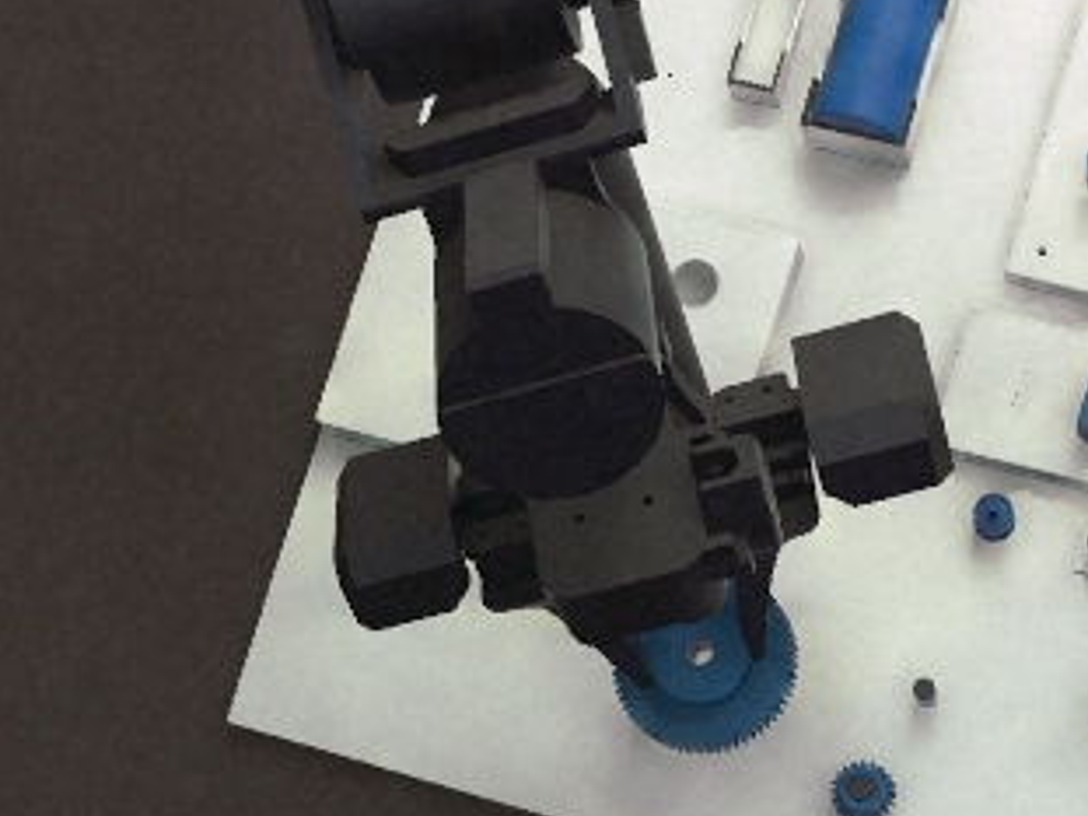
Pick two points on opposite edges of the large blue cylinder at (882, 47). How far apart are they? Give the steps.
Real size: about 3.3 cm
Edge pixels: (836, 33), (926, 61)
Apparent size = sqrt((926 - 836)^2 + (61 - 33)^2) = 94 px
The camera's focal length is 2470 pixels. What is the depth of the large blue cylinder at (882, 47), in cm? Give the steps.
Distance = focal length * real size / apparent size = 2470 * 3.3 / 94 = 86.7 cm
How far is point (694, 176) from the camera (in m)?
0.886
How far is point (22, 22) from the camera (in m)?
0.949
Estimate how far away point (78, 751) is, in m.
0.905
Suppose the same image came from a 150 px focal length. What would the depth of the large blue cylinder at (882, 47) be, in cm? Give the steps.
Distance = focal length * real size / apparent size = 150 * 3.3 / 94 = 5.3 cm
